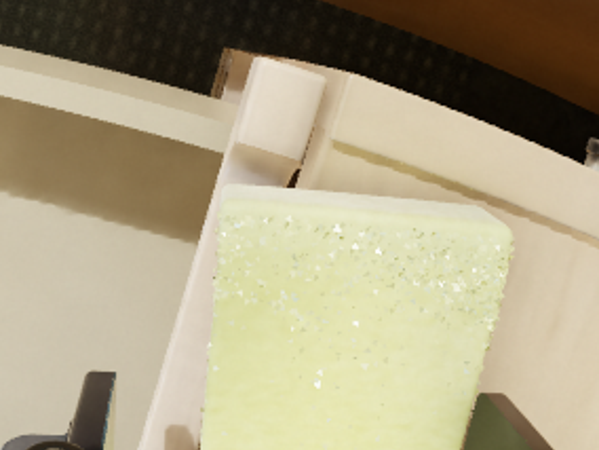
The yellow-green sponge at x=336, y=288 has a depth from the camera of sixteen centimetres.
The surface at x=285, y=1 is at a depth of eighty-five centimetres.
The actual distance between the yellow-green sponge at x=336, y=288 and the surface at x=285, y=1 is close to seventy-five centimetres.
A straight line from the surface at x=28, y=136 to the surface at x=199, y=368 would be nineteen centimetres long.
The surface at x=28, y=136 is farther from the camera than the surface at x=496, y=341 by fifteen centimetres.
